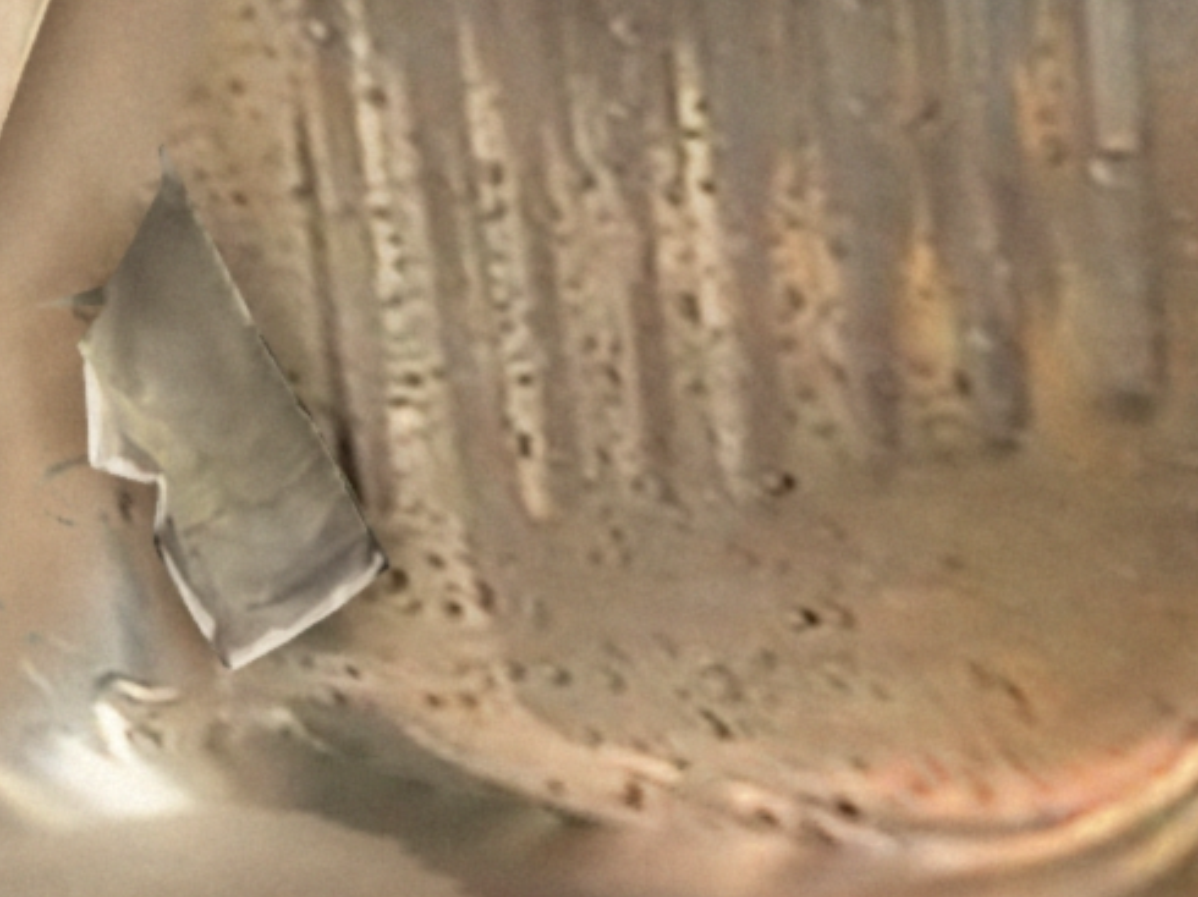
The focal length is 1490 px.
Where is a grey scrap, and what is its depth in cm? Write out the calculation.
Position in the image: (184, 431)
Opposite edges: (111, 276), (305, 628)
Span in the image = √((305 - 111)² + (628 - 276)²) = 402 px
Actual span ≈ 7.9 cm
Depth = focal length × actual span / span in the image = 1490 × 7.9 / 402 = 29.3 cm
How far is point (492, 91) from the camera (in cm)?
28.0
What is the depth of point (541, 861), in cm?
28.1
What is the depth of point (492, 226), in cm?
28.4
